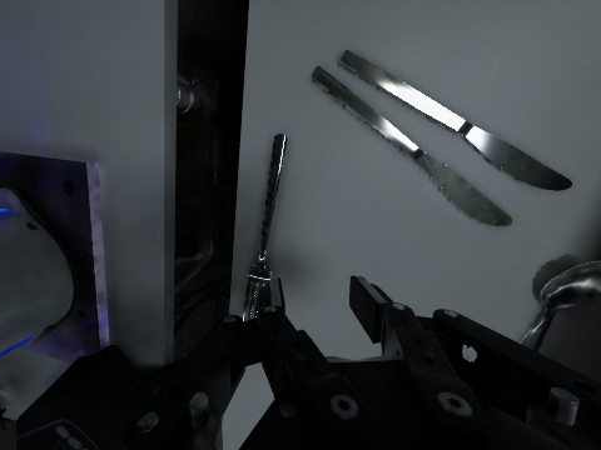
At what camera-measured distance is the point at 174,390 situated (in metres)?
0.069

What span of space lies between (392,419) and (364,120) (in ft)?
0.711

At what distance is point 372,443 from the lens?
6.2 centimetres

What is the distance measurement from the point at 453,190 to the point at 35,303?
0.403 meters

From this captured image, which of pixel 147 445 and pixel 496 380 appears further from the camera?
pixel 496 380

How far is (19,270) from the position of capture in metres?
0.186

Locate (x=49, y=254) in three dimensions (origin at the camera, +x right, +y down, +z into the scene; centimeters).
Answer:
(-25.7, 2.9, 21.1)

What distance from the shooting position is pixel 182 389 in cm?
6.9

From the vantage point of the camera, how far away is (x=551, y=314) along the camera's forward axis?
0.273 m

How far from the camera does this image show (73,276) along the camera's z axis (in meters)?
0.228

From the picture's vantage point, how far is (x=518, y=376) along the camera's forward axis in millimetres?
93

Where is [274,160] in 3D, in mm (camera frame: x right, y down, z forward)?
(-30, -62, 237)

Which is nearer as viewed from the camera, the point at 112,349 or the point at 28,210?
the point at 28,210

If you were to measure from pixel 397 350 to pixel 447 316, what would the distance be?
0.113ft

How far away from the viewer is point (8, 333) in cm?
18.6

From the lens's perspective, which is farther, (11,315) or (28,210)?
(28,210)

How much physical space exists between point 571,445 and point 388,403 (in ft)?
0.143

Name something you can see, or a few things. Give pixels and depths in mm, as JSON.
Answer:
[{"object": "spoon", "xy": [562, 294], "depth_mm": 269}, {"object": "silver knife", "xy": [470, 200], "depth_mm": 247}, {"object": "silver fork", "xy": [263, 278], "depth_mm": 272}]
